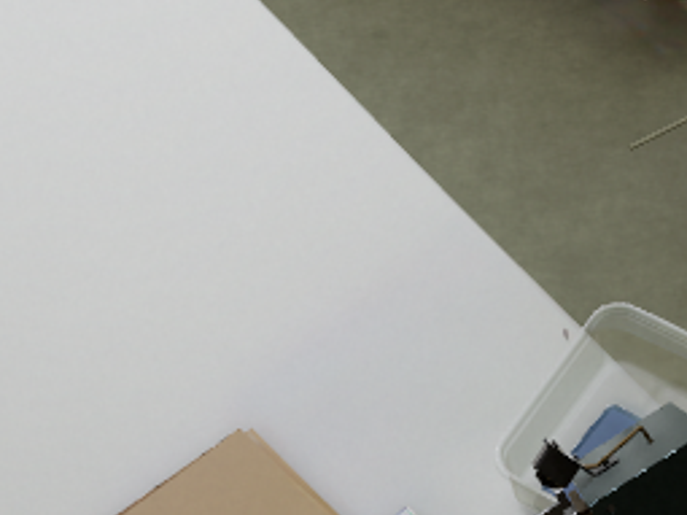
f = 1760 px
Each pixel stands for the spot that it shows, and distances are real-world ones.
Straight-line distance, the point at (491, 149) to the point at (149, 171): 3.6 ft.
The point at (149, 171) has a depth from the camera of 4.9 ft.
From where the picture was taken, the point at (311, 513) is about 4.1 ft away.
